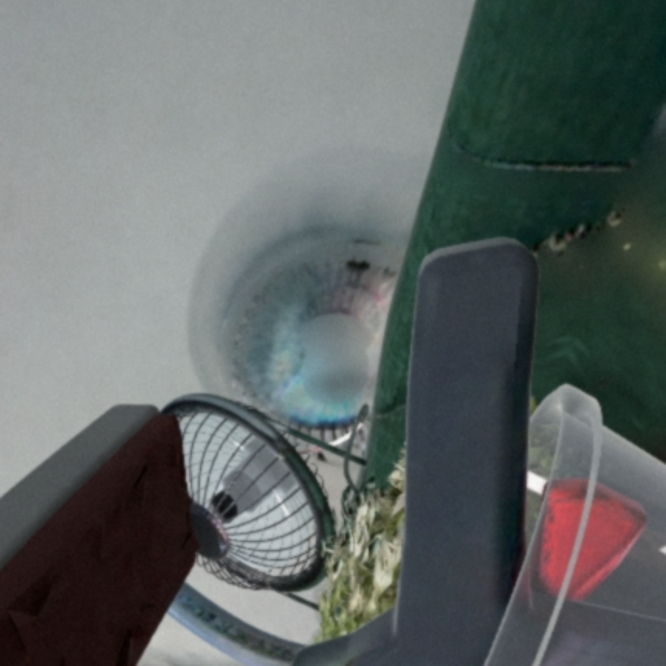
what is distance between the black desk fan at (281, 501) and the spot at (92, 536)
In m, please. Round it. 0.37 m
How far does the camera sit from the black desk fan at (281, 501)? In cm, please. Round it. 41 cm
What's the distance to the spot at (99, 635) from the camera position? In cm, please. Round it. 5 cm
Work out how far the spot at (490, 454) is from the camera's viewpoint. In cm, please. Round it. 14 cm
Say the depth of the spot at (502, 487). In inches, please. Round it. 6 in
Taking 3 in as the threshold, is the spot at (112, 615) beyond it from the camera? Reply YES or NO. NO
